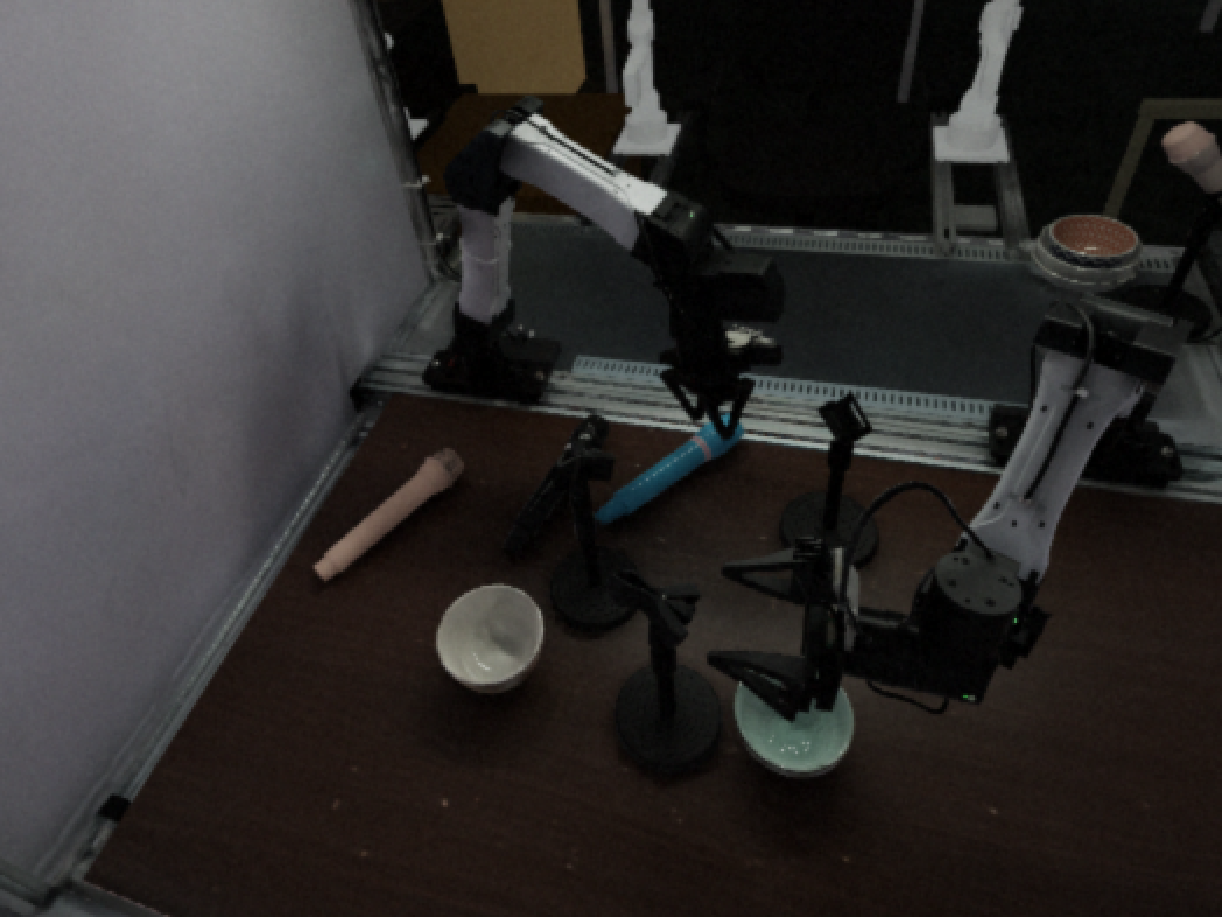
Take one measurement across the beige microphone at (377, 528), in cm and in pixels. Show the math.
True size ~ 23.3 cm
Opposite edges: (322, 580), (457, 455)
Size in pixels = sqrt((457 - 322)**2 + (580 - 455)**2) = 184 px
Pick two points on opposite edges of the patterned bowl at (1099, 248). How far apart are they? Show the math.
True size ~ 12.4 cm
Opposite edges: (1049, 242), (1137, 242)
Size in pixels = 1137 - 1049 = 88 px
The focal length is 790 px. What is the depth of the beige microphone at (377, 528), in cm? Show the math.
Depth = focal length * true size / size in pixels = 790 * 23.3 / 184 = 100.0 cm
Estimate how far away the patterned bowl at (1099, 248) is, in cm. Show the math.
Depth = focal length * true size / size in pixels = 790 * 12.4 / 88 = 111.3 cm
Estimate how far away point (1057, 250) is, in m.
1.189
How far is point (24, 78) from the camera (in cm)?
71.4
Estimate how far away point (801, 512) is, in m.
0.969
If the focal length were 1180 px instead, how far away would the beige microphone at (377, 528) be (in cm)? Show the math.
Depth = focal length * true size / size in pixels = 1180 * 23.3 / 184 = 149.4 cm
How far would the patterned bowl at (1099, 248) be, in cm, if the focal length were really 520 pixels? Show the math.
Depth = focal length * true size / size in pixels = 520 * 12.4 / 88 = 73.3 cm
